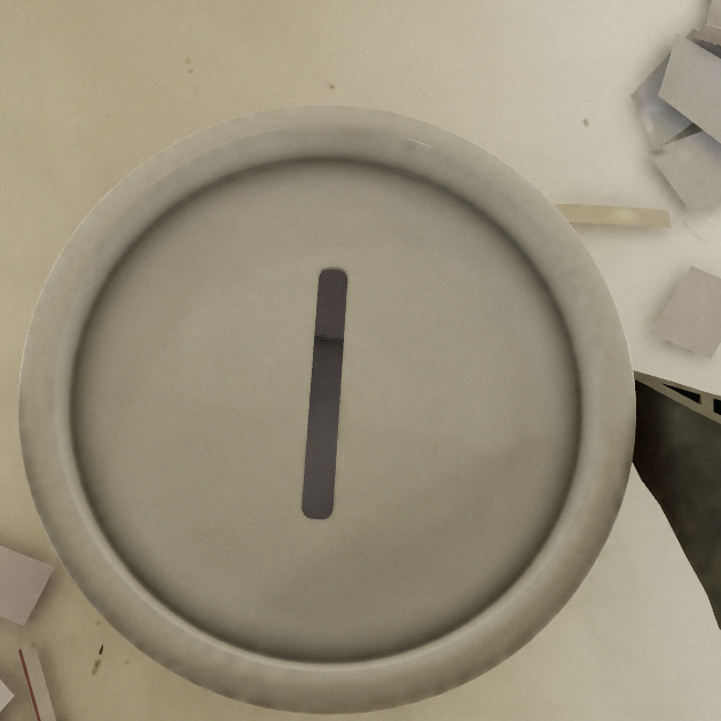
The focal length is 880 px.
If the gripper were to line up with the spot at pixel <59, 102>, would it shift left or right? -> Left.
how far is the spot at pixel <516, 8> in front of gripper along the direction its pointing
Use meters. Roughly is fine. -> 0.15 m.
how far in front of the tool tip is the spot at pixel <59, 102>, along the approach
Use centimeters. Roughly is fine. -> 13 cm.
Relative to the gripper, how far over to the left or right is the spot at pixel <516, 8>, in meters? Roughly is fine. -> 0.06 m right.
